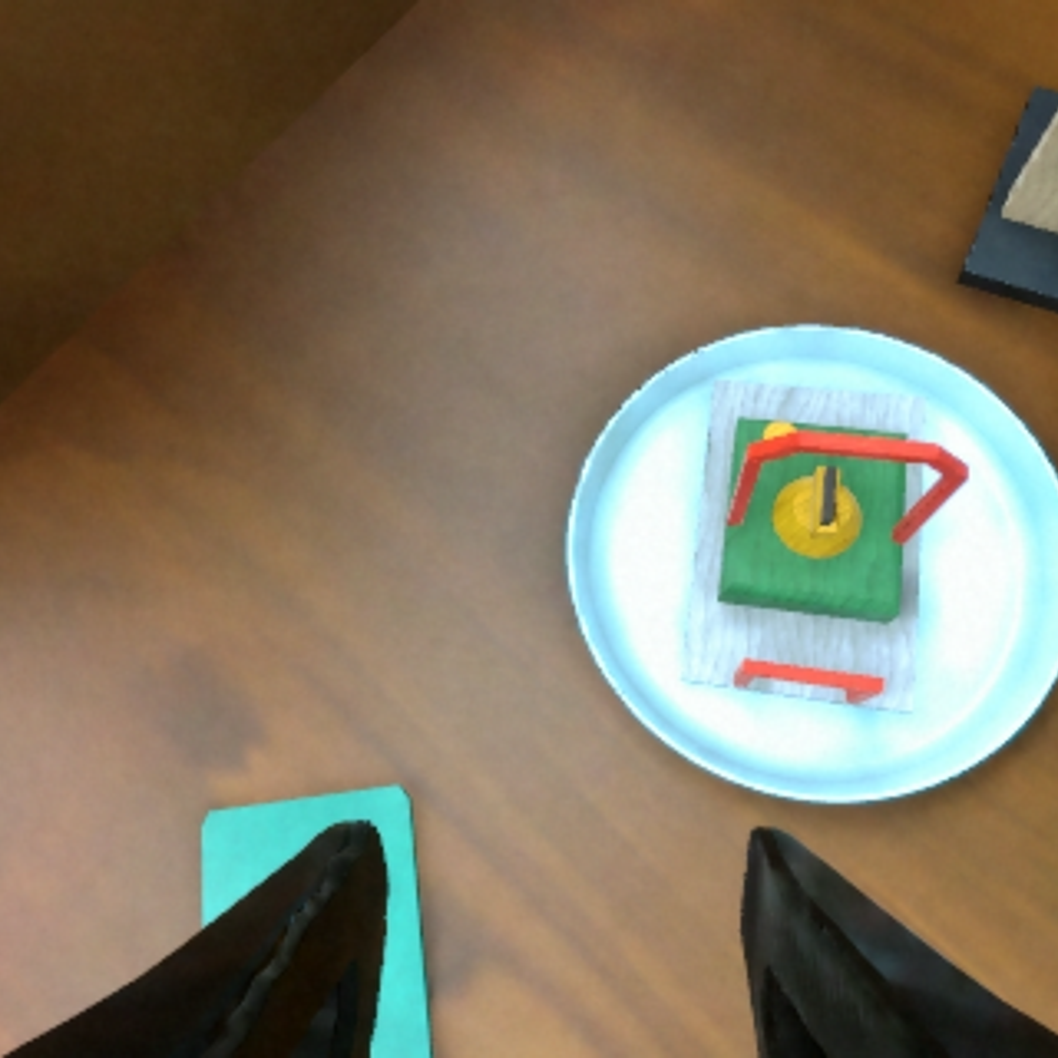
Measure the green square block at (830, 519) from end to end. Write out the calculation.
Real size: about 12.8 cm
Edge pixels: (810, 700), (845, 390)
Apparent size = sqrt((845 - 810)^2 + (700 - 390)^2) = 312 px
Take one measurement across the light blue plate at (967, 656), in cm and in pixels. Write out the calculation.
Real size: about 18.5 cm
Edge pixels: (824, 328), (824, 799)
Apparent size = 799 - 328 = 471 px
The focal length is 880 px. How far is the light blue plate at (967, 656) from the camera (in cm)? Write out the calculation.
Depth = focal length * real size / apparent size = 880 * 18.5 / 471 = 34.6 cm
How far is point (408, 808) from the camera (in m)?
0.34
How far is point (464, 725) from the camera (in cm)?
35.1
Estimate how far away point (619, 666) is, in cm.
34.0
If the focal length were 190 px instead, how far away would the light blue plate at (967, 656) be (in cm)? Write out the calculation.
Depth = focal length * real size / apparent size = 190 * 18.5 / 471 = 7.5 cm
